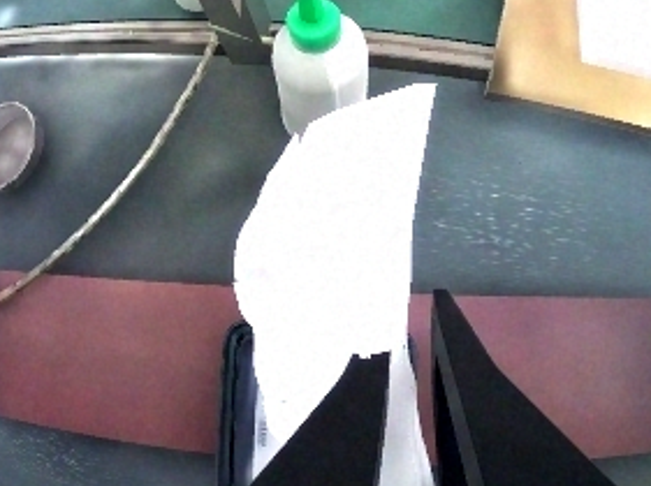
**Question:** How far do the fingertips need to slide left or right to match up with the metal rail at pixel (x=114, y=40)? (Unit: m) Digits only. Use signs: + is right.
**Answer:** -0.233

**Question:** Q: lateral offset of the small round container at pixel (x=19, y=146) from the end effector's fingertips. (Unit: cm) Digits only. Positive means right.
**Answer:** -31.7

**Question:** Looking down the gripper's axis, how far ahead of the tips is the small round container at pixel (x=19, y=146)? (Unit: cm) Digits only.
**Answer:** 23.8

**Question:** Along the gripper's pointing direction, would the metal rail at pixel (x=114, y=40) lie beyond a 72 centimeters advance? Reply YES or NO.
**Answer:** NO

